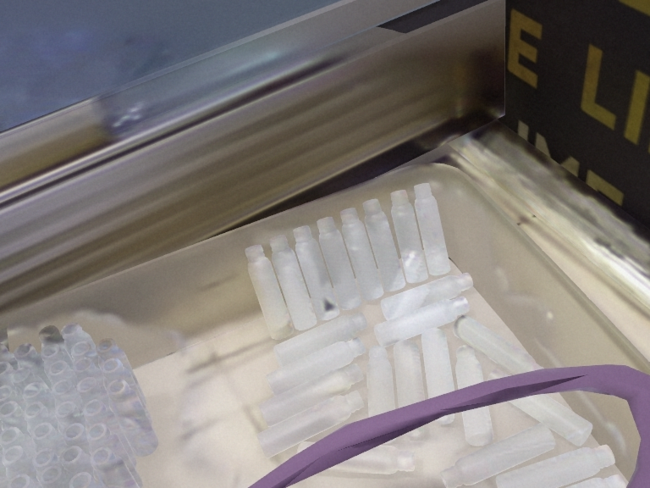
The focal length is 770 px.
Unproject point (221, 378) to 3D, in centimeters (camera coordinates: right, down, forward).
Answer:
(-6.8, 8.8, 50.4)

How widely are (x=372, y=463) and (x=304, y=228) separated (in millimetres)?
161

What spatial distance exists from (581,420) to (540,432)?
25 mm

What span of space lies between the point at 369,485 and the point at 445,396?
0.307m

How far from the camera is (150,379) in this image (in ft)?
1.672

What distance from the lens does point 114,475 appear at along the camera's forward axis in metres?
0.399

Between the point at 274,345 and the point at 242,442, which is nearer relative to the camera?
the point at 242,442

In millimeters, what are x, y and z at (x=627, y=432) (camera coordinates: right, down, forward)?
(163, 101, 415)

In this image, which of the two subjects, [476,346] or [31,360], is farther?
[476,346]

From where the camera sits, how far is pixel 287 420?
1.501 feet

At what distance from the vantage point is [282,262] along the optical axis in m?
0.502

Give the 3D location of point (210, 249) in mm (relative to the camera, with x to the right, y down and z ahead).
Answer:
(-74, 4, 494)

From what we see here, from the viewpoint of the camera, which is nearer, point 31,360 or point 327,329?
point 31,360

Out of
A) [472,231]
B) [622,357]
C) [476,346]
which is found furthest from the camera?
[472,231]

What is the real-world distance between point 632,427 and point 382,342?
0.158 meters

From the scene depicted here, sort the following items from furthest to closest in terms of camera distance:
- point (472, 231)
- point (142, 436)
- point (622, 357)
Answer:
point (472, 231) > point (142, 436) > point (622, 357)

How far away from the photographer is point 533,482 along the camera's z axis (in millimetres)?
411

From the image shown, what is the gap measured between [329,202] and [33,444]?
232 mm

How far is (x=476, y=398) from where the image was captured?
5.62 inches

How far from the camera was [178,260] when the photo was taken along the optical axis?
48.9 cm

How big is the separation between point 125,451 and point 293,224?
0.582 feet

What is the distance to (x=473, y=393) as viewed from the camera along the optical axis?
145 mm

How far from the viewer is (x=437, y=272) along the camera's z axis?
0.538 metres
